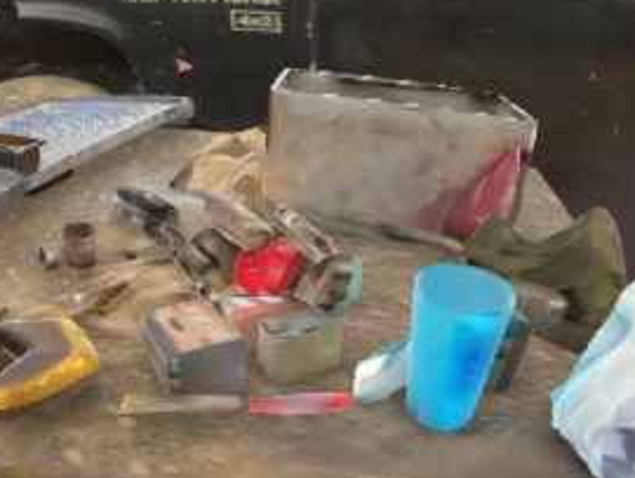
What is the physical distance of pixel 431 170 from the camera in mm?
664

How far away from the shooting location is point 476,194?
0.66 meters

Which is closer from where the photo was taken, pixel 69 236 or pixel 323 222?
pixel 69 236

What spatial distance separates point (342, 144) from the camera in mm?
658

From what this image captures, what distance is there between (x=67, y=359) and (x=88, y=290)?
0.444 feet

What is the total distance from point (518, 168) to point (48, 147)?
586mm

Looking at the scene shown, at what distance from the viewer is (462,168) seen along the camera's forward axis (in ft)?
2.17

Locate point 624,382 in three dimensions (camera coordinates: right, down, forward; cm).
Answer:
(20.2, 9.4, 37.0)

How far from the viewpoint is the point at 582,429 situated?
1.279 ft

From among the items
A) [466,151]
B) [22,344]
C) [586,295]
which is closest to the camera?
[22,344]

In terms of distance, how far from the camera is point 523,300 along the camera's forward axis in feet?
1.84

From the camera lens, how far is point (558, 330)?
53.1 cm

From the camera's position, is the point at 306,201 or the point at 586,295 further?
the point at 306,201

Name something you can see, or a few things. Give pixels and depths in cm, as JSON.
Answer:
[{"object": "blue plastic cup", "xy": [459, 366], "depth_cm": 39.0}, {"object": "grey metal box", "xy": [375, 133], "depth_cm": 65.1}]

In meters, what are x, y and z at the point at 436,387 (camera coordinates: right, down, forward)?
(0.079, 0.098, 0.404)

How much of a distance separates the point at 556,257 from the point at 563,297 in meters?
0.04

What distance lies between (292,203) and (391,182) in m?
0.11

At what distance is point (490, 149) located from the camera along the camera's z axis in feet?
2.13
